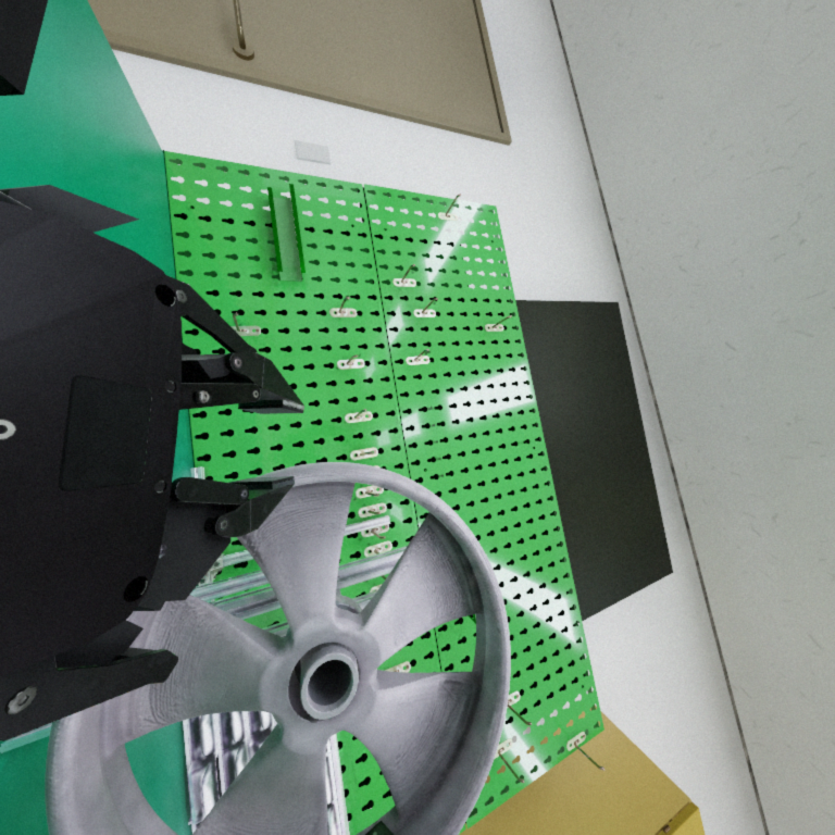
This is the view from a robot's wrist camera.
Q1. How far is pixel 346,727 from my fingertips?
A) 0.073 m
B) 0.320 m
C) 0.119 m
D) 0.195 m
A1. D) 0.195 m

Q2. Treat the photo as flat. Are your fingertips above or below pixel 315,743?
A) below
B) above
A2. B) above

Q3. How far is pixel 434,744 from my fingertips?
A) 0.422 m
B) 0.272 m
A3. B) 0.272 m

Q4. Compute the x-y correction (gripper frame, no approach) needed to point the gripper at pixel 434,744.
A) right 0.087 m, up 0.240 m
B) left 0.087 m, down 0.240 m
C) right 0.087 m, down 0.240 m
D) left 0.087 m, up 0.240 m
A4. C) right 0.087 m, down 0.240 m

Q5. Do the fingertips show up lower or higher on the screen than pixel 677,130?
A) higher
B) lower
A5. B) lower

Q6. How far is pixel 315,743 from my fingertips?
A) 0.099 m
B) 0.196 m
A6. B) 0.196 m

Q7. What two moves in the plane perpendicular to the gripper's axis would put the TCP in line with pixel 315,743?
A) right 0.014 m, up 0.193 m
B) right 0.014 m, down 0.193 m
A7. B) right 0.014 m, down 0.193 m

